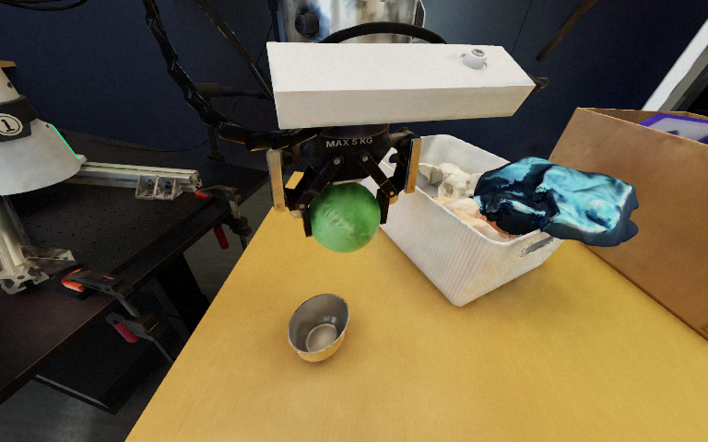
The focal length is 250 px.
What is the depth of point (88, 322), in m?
0.34
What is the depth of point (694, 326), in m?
0.43
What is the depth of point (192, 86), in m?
0.13
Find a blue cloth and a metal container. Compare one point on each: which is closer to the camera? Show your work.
Blue cloth: at (608, 203), depth: about 33.4 cm
Metal container: at (318, 317), depth: about 39.1 cm
Depths: 33.4 < 39.1
Closer to the camera: blue cloth
